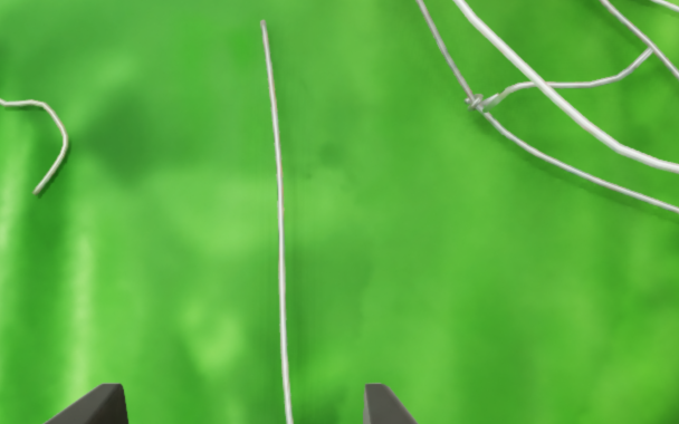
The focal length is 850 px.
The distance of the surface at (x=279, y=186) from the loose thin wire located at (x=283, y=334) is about 3.3 cm.
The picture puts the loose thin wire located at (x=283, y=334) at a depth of 17.5 cm.
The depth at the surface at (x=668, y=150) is 18.7 cm.
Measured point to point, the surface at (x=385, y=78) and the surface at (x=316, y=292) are 5.4 cm apart.
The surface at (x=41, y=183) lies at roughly 20.1 cm from the camera.
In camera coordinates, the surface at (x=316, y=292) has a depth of 18.5 cm.
